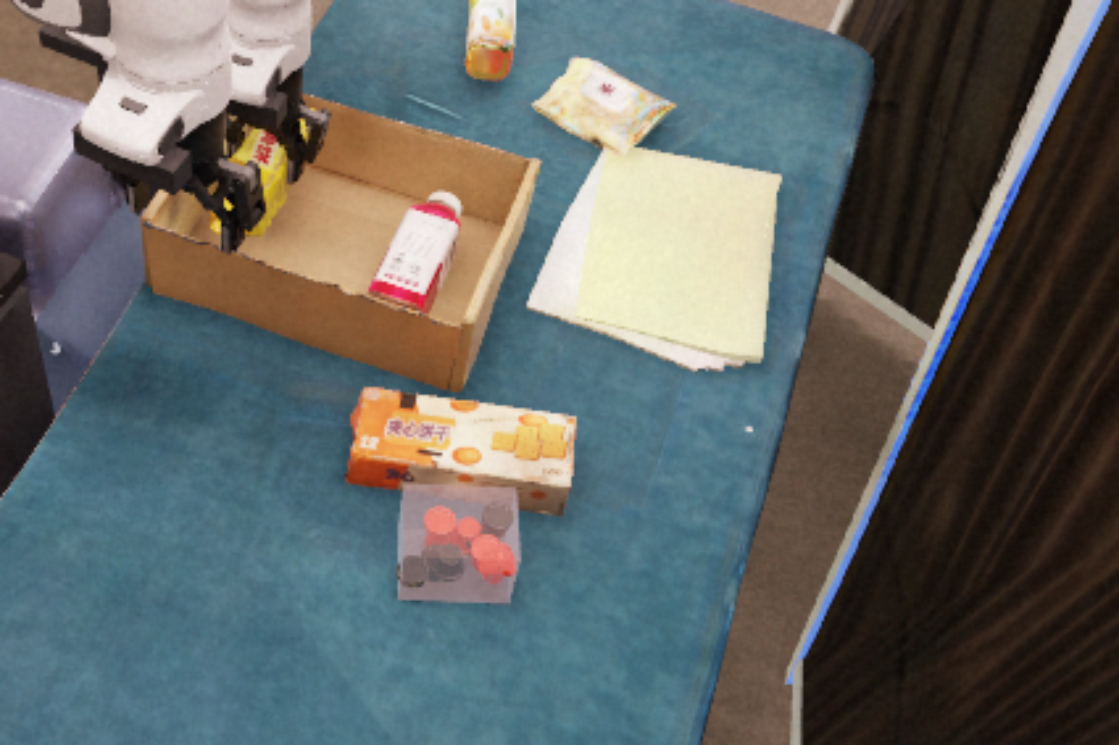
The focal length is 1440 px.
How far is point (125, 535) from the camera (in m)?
1.41
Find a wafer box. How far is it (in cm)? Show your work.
Pixel: (385, 427)
Opposite edges: (353, 434), (571, 467)
Apparent span = √((571 - 353)² + (467 - 434)²) = 220 px
Real span ≈ 21.8 cm
Depth = focal length × real span / apparent span = 1440 × 21.8 / 220 = 142.7 cm
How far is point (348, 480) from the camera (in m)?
1.46
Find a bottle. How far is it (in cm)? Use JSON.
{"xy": [483, 1], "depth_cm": 184.2}
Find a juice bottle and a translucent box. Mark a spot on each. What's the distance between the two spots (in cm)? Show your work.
Juice bottle: at (406, 282), depth ≈ 154.1 cm
Translucent box: at (483, 543), depth ≈ 132.9 cm
Difference in the image plane ≈ 25.9 cm
Depth difference = 154.1 - 132.9 = 21.2 cm
Total distance = √(difference in the image plane² + depth difference²) = √(25.9² + 21.2²) = 33.5 cm
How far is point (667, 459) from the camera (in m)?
1.50
